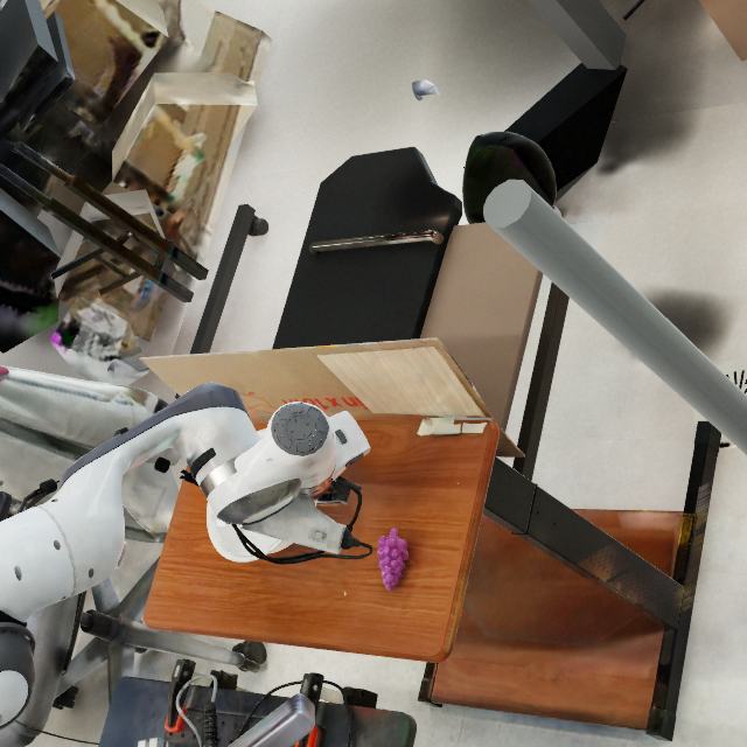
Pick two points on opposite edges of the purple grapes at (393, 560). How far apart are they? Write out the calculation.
Physical size ≈ 7.2 cm
Opposite edges: (390, 532), (396, 584)
Size in the image = √((396 - 390)² + (584 - 532)²) = 52 px
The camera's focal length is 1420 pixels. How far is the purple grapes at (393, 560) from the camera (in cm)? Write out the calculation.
Depth = focal length × physical size / size in the image = 1420 × 7.2 / 52 = 196.6 cm
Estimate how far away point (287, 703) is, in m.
1.543
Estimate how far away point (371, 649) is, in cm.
194.3
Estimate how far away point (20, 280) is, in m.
3.789
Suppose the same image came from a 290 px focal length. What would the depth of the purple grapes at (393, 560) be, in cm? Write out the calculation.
Depth = focal length × physical size / size in the image = 290 × 7.2 / 52 = 40.2 cm
